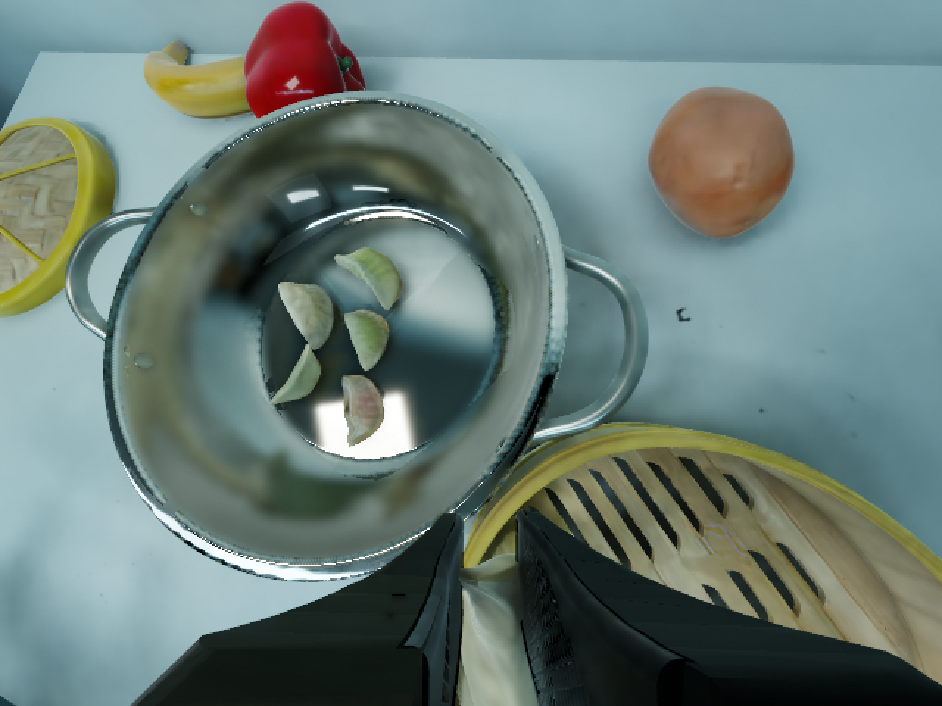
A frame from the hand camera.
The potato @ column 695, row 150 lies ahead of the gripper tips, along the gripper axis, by 7 centimetres.
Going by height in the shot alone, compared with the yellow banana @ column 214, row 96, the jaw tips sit lower.
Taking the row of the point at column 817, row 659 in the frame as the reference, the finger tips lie above it.
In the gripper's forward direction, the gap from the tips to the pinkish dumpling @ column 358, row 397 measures 13 centimetres.
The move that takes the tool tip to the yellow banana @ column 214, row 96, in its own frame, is 24 centimetres left, 30 centimetres up and 17 centimetres forward.
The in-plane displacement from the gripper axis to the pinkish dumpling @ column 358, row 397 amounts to 8 centimetres left and 3 centimetres up.
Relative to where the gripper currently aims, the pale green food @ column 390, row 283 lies 6 centimetres left and 12 centimetres up.
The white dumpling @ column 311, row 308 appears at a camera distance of 23 centimetres.
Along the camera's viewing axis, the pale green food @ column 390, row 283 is 23 centimetres out.
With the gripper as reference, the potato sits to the right.
